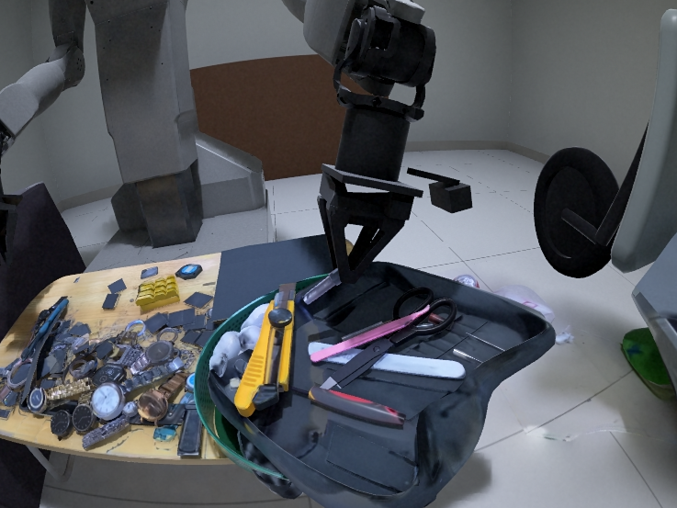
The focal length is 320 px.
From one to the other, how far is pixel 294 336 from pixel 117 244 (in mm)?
725

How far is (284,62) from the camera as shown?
1652mm

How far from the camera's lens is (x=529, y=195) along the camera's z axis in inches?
64.64

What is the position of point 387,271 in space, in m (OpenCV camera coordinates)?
(0.058, 0.021, 0.380)

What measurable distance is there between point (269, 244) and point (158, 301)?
0.25 metres

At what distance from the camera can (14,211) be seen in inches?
11.71

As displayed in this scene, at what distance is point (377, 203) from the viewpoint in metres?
0.28

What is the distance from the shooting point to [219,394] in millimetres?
247

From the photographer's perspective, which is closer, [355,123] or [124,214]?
[355,123]

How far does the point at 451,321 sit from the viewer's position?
11.82 inches

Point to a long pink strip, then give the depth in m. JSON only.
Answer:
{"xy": [377, 332], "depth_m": 0.305}

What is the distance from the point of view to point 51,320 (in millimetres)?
390

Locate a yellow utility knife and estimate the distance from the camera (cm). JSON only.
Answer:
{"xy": [278, 318], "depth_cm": 31.0}

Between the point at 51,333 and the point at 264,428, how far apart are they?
454 millimetres

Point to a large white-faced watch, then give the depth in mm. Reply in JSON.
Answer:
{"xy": [110, 400], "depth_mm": 275}

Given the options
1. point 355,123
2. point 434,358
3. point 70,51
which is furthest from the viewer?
point 70,51

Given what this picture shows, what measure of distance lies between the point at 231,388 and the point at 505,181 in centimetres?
207.5

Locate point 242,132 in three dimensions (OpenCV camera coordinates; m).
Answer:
(-0.575, -0.732, 1.793)

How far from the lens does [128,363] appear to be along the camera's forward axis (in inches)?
13.41

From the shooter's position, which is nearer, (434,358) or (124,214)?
(434,358)
